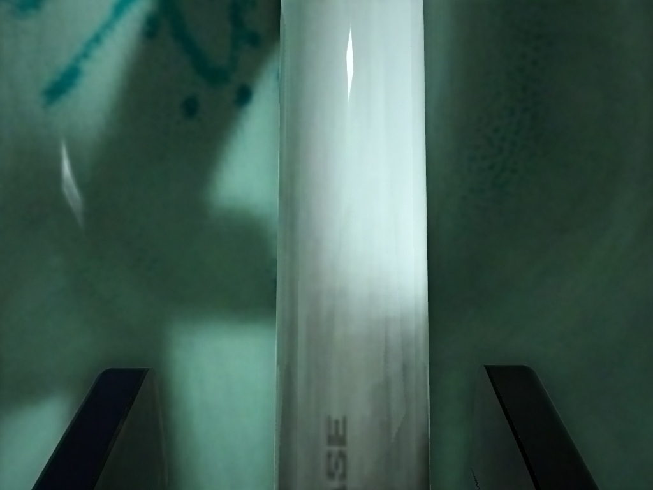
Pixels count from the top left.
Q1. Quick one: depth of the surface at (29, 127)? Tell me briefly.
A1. Close to 10.5 centimetres.

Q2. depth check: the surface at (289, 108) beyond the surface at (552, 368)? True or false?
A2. false

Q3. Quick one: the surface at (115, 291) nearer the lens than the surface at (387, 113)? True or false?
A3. false

